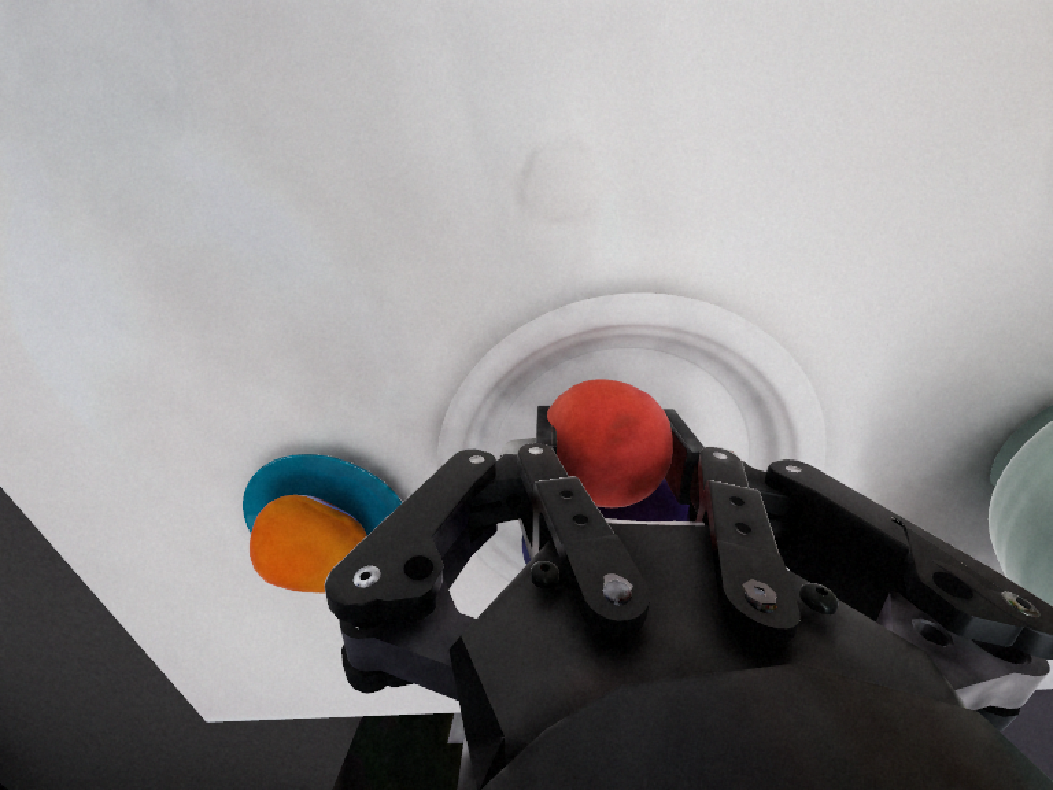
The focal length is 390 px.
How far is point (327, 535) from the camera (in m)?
0.191
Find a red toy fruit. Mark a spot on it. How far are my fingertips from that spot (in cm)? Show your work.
Where the fingertips would meet: at (606, 423), depth ≈ 16.8 cm
Red toy fruit: at (614, 447), depth ≈ 12.8 cm
Forward = object depth - fingertip depth = 12.8 - 16.8 = -4.0 cm
Right of the fingertips ≈ -0.5 cm
Down from the fingertips ≈ 0.5 cm
Total distance = sqrt(forward^2 + right^2 + down^2) = sqrt((-4.0)^2 + (-0.5)^2 + 0.5^2) = 4.1 cm
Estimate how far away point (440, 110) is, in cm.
14.8
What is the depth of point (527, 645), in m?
0.066
